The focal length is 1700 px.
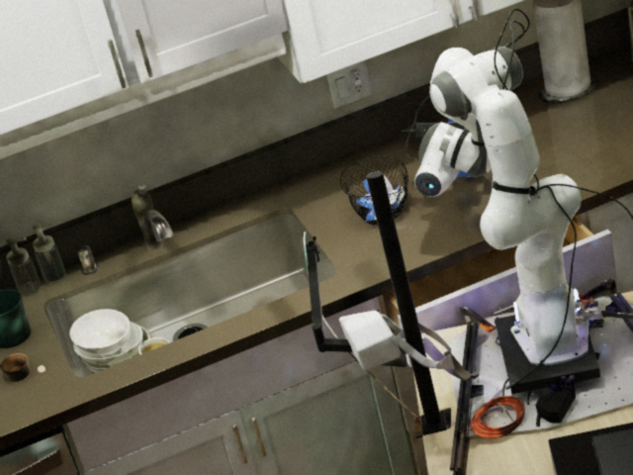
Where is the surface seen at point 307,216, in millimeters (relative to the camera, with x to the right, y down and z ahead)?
(-25, -57, 4598)

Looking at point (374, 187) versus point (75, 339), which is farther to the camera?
point (75, 339)

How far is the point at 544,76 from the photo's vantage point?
481.0cm

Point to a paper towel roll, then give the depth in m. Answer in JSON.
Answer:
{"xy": [561, 31], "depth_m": 4.671}

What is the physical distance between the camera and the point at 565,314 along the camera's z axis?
3933mm

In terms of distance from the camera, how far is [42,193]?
4.540 metres

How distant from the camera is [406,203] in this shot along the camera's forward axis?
14.938 ft

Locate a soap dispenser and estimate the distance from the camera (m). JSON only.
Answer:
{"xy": [21, 274], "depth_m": 4.515}

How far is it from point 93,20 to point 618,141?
58.42 inches

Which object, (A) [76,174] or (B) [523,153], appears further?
(A) [76,174]

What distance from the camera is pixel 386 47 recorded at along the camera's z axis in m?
4.329

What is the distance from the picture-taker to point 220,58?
4.208 m

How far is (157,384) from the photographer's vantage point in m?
4.186

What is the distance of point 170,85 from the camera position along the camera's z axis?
419.3 cm

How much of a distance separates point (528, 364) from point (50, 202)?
1.396 meters

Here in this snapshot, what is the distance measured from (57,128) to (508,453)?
1.335 metres

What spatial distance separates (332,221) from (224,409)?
1.979 ft

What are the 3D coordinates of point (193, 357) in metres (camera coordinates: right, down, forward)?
(-0.303, 0.296, 4.190)

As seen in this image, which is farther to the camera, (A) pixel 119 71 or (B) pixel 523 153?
(A) pixel 119 71
